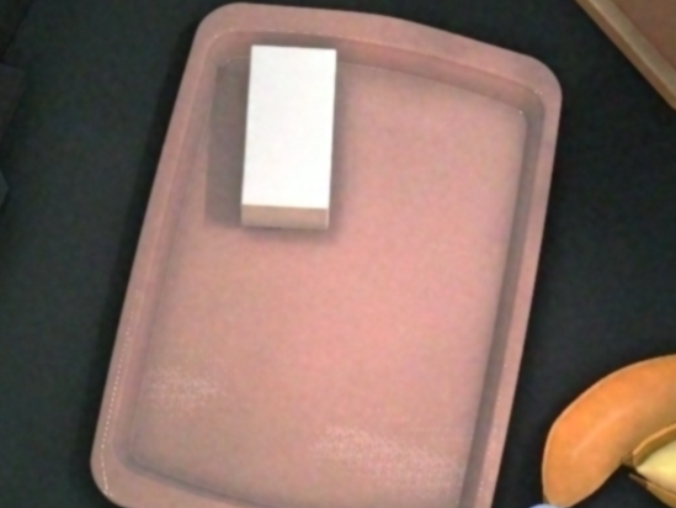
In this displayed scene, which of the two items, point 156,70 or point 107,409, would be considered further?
point 156,70

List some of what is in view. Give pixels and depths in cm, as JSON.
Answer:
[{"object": "white block", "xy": [269, 200], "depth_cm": 91.9}]

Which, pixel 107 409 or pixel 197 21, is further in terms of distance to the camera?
pixel 197 21

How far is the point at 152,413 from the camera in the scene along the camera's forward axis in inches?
35.71

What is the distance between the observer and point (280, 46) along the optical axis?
965mm

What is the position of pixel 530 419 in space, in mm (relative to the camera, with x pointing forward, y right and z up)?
(913, 73, -63)

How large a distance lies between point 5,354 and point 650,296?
251 millimetres

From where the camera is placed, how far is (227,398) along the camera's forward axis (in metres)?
0.910

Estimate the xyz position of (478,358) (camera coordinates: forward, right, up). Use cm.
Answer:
(92.0, 5.4, -4.0)

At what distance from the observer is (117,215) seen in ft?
3.090

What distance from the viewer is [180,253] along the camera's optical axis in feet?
3.062

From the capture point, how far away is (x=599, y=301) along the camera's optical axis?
933 mm

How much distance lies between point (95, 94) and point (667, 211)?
0.233 meters

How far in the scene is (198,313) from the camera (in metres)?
0.923

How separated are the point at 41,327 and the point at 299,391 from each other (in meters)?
0.103

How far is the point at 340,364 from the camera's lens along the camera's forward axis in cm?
91.7

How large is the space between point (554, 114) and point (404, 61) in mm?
65
